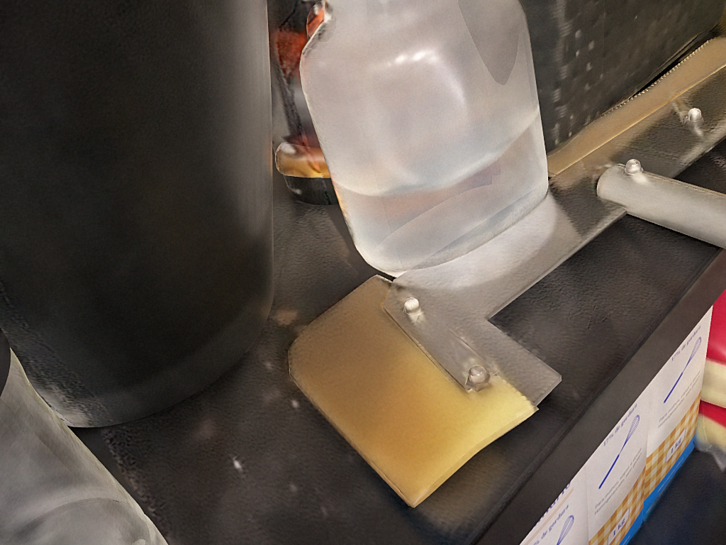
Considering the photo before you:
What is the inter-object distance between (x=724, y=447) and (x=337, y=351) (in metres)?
0.41

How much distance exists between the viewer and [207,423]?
0.27 metres

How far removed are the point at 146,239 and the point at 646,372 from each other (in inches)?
6.99

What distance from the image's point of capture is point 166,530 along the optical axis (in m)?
0.24

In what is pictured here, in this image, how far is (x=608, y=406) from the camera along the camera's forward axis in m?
0.26

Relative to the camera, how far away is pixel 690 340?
476 mm

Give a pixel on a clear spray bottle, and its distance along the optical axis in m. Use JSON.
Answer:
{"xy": [409, 129], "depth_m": 0.271}

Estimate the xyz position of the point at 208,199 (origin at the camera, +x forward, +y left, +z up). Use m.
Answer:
(0.226, 0.045, 0.021)

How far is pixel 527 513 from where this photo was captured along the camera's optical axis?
0.783 feet

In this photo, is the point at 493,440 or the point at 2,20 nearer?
the point at 2,20

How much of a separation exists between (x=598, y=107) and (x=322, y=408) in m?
0.20

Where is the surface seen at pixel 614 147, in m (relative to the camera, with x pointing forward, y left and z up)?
(0.348, -0.112, 0.056)

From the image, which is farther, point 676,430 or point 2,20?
point 676,430

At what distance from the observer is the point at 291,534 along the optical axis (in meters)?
0.23

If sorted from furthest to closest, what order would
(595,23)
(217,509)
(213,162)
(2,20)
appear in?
(595,23), (217,509), (213,162), (2,20)

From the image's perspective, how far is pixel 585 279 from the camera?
294mm

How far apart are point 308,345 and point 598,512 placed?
0.840 ft

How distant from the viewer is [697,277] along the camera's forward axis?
0.932 ft
